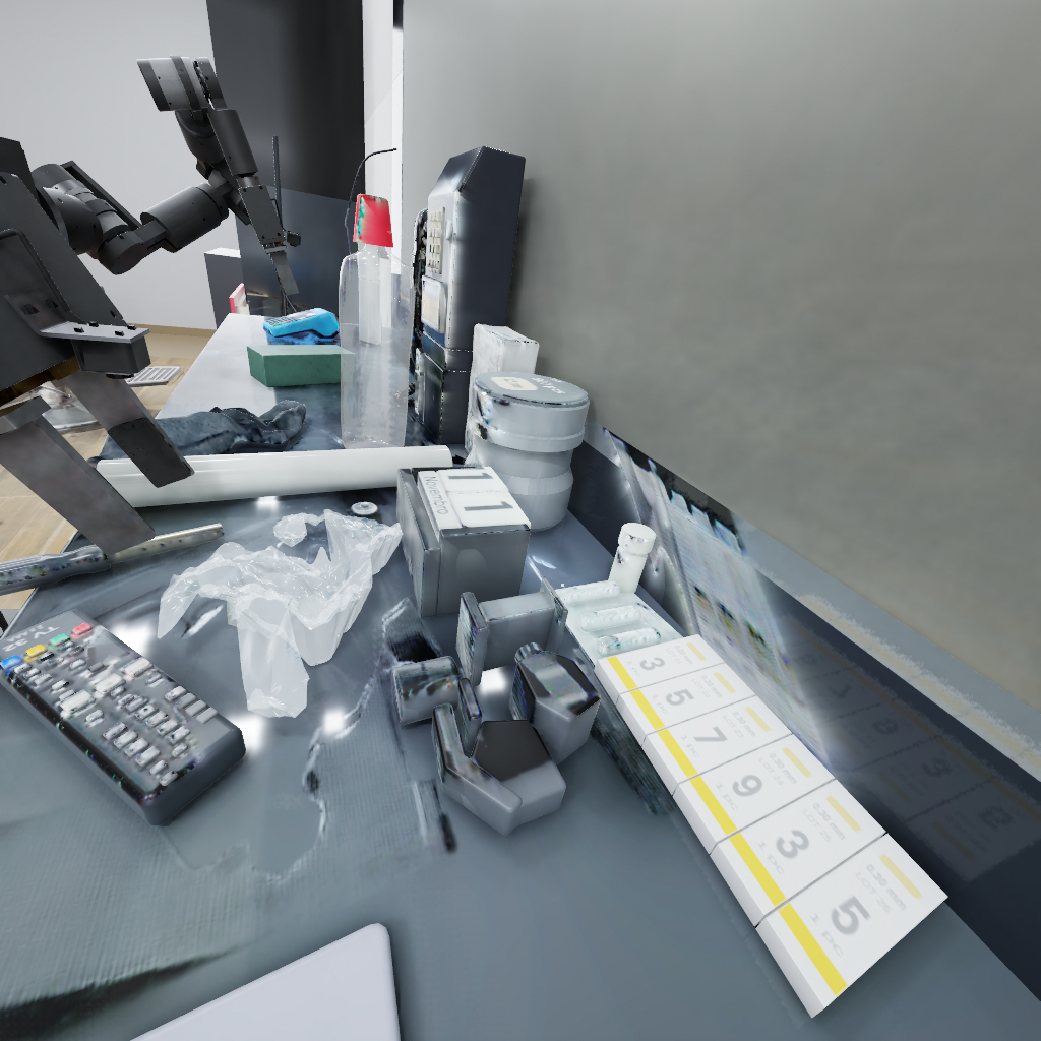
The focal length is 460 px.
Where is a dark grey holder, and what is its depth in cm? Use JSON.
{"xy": [492, 789], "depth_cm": 22.1}
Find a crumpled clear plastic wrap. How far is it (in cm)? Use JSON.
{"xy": [284, 625], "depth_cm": 24.9}
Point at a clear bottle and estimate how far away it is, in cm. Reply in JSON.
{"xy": [363, 358], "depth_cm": 51.4}
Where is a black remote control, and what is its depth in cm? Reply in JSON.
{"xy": [167, 750], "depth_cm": 21.5}
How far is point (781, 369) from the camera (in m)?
0.281
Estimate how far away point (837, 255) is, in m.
0.247
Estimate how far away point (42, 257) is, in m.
0.242
